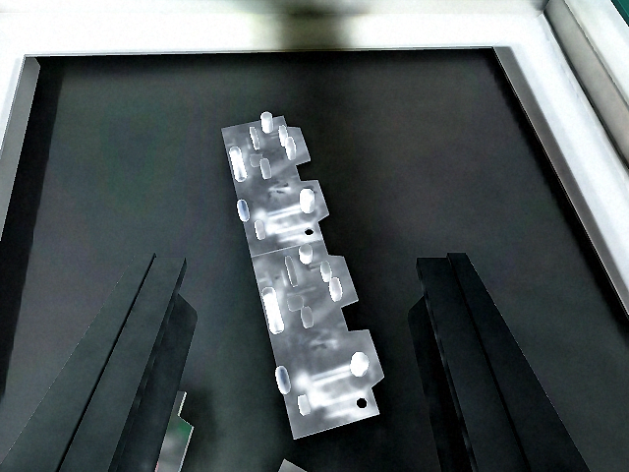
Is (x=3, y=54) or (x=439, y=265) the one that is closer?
(x=439, y=265)

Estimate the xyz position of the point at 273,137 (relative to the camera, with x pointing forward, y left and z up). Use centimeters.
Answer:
(24.1, 2.1, 5.1)

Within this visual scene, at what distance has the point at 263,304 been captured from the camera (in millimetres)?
197

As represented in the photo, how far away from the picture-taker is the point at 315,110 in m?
0.252

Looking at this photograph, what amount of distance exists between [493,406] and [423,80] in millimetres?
218

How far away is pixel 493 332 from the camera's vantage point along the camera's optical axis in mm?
94

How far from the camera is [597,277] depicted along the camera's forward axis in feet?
0.671

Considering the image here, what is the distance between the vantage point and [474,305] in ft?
0.329

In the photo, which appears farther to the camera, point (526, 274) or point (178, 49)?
point (178, 49)

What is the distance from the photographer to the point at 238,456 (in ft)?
0.560

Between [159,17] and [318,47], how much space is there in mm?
90

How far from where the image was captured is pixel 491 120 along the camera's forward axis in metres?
0.248

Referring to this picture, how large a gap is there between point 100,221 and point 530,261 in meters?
0.197

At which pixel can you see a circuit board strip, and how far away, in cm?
(268,167), 22.1 cm

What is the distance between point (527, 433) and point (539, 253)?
0.498ft

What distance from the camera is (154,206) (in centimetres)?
22.3

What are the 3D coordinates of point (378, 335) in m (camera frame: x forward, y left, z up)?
(0.192, -0.026, -0.041)

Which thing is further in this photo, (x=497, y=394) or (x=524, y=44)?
(x=524, y=44)
